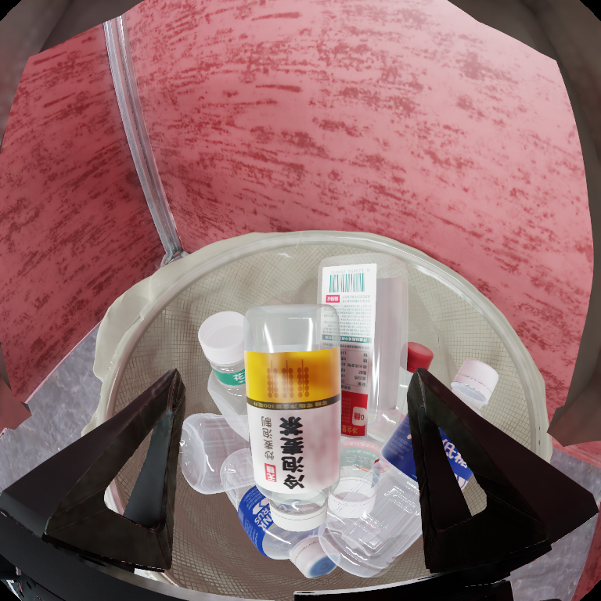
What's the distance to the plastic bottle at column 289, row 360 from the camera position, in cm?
13.8 cm.
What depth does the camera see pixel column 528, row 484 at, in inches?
1.5 in.
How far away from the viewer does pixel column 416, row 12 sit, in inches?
5.1 in.
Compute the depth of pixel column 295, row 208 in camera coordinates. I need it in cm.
37.3 cm.
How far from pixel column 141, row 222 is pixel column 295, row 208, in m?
0.417 m.
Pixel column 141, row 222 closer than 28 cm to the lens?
No.
